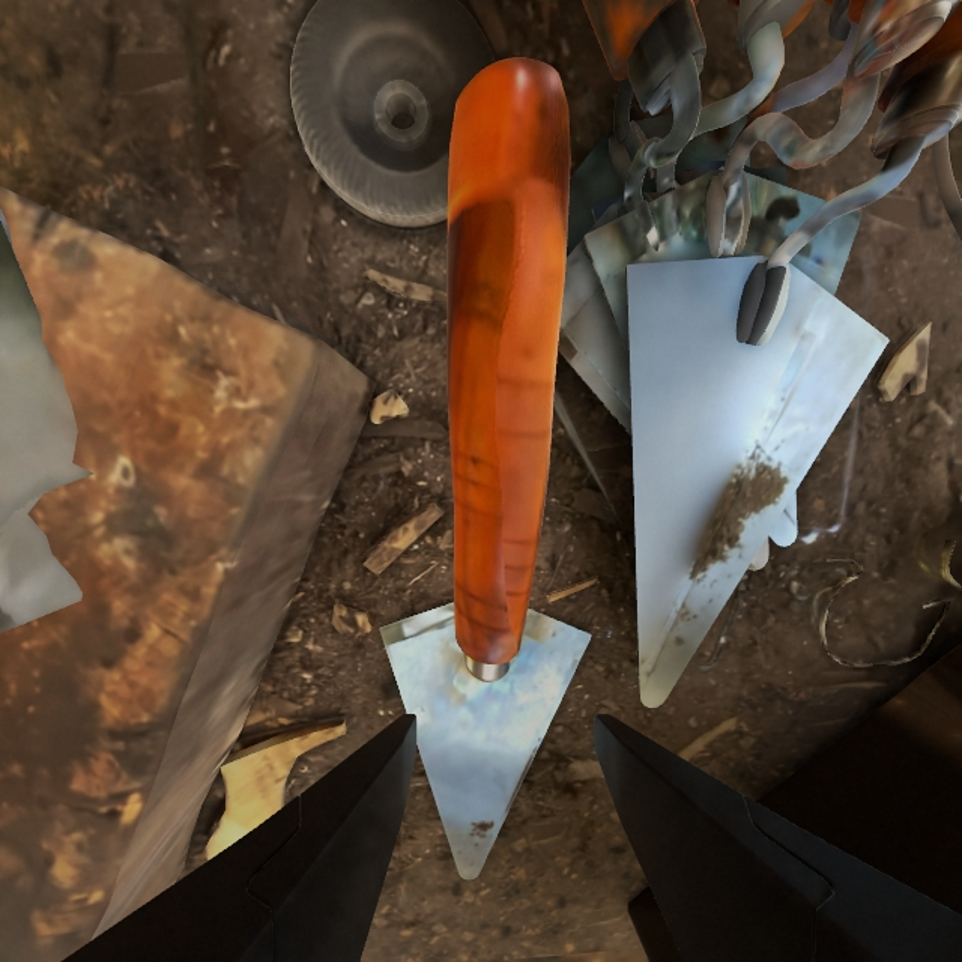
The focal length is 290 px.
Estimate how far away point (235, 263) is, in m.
0.15
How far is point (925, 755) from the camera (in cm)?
16.1
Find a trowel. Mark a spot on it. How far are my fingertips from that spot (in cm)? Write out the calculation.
Where the fingertips would meet: at (505, 724), depth: about 8.3 cm
Trowel: at (507, 230), depth: about 6.5 cm
Ahead = object depth - fingertip depth = 6.5 - 8.3 = -1.8 cm
Right of the fingertips: about -0.1 cm
Down from the fingertips: about -12.6 cm
Total distance = sqrt(ahead^2 + right^2 + down^2) = sqrt((-1.8)^2 + (-0.1)^2 + (-12.6)^2) = 12.7 cm
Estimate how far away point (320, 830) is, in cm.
4.3
